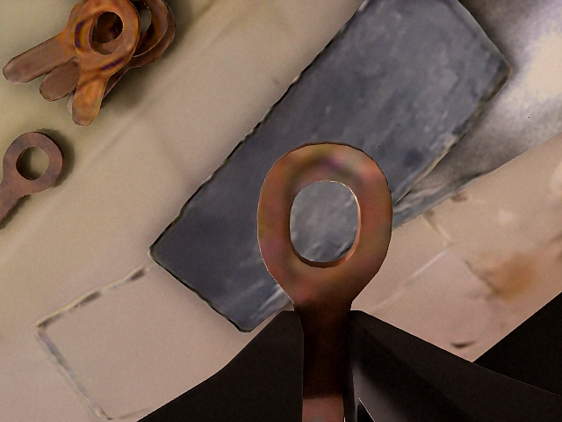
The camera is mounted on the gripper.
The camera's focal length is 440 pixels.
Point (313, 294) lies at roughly 68mm from the camera.
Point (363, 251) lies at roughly 66mm from the camera.
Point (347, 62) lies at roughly 148mm from the camera.
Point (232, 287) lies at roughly 170mm from the camera.
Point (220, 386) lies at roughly 34mm from the camera.
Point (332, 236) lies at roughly 166mm from the camera.
